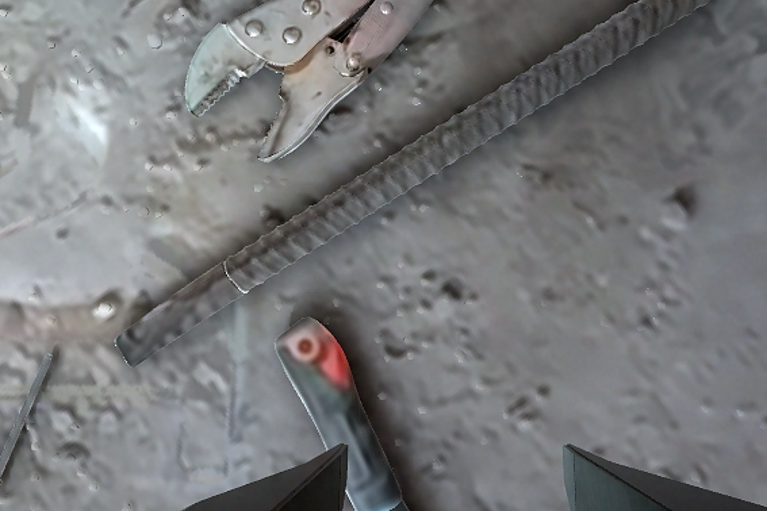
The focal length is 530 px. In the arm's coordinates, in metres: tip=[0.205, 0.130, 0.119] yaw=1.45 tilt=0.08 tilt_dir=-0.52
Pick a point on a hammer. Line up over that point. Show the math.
Hammer: pixel (378, 484)
Where the gripper would land: (454, 423)
Offset right in the picture ≈ -0.034 m
Offset up in the picture ≈ -0.023 m
Picture right, in the arm's axes = (cos(yaw), sin(yaw)) = (cos(1.45), sin(1.45)) = (0.121, 0.993)
Picture up, in the arm's axes = (-sin(yaw), cos(yaw)) = (-0.993, 0.121)
Move = offset right × picture right + offset up × picture up = -0.034 × (0.121, 0.993) + (-0.023) × (-0.993, 0.121) = (0.019, -0.037) m
New position = tip + move = (0.205, 0.130) + (0.019, -0.037) = (0.224, 0.093) m
Length of the move = √(0.019² + (-0.037)²) = 0.042 m
Lined up before the move (within 0.02 m)? 0.042 ≥ 0.02, so no
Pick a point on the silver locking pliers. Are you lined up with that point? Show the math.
Silver locking pliers: pixel (276, 42)
Where the gripper would land: (454, 423)
Offset right in the picture ≈ -0.086 m
Offset up in the picture ≈ 0.184 m
Picture right, in the arm's axes = (cos(yaw), sin(yaw)) = (cos(1.45), sin(1.45)) = (0.121, 0.993)
Picture up, in the arm's axes = (-sin(yaw), cos(yaw)) = (-0.993, 0.121)
Move = offset right × picture right + offset up × picture up = -0.086 × (0.121, 0.993) + 0.184 × (-0.993, 0.121) = (-0.193, -0.063) m
New position = tip + move = (0.205, 0.130) + (-0.193, -0.063) = (0.012, 0.067) m
Length of the move = √((-0.193)² + (-0.063)²) = 0.203 m
Lined up (within 0.02 m)? 0.203 ≥ 0.02, so no
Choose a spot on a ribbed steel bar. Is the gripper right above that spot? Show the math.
Ribbed steel bar: pixel (279, 256)
Where the gripper would land: (454, 423)
Offset right in the picture ≈ -0.081 m
Offset up in the picture ≈ 0.080 m
Picture right, in the arm's axes = (cos(yaw), sin(yaw)) = (cos(1.45), sin(1.45)) = (0.121, 0.993)
Picture up, in the arm's axes = (-sin(yaw), cos(yaw)) = (-0.993, 0.121)
Move = offset right × picture right + offset up × picture up = -0.081 × (0.121, 0.993) + 0.080 × (-0.993, 0.121) = (-0.089, -0.071) m
New position = tip + move = (0.205, 0.130) + (-0.089, -0.071) = (0.116, 0.059) m
Length of the move = √((-0.089)² + (-0.071)²) = 0.114 m
Lined up (within 0.02 m)? 0.114 ≥ 0.02, so no
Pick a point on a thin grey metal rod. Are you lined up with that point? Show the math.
Thin grey metal rod: pixel (15, 437)
Where the gripper would land: (454, 423)
Offset right in the picture ≈ -0.213 m
Offset up in the picture ≈ -0.007 m
Picture right, in the arm's axes = (cos(yaw), sin(yaw)) = (cos(1.45), sin(1.45)) = (0.121, 0.993)
Picture up, in the arm's axes = (-sin(yaw), cos(yaw)) = (-0.993, 0.121)
Move = offset right × picture right + offset up × picture up = -0.213 × (0.121, 0.993) + (-0.007) × (-0.993, 0.121) = (-0.019, -0.212) m
New position = tip + move = (0.205, 0.130) + (-0.019, -0.212) = (0.186, -0.082) m
Length of the move = √((-0.019)² + (-0.212)²) = 0.213 m
Lined up (within 0.02 m)? 0.213 ≥ 0.02, so no
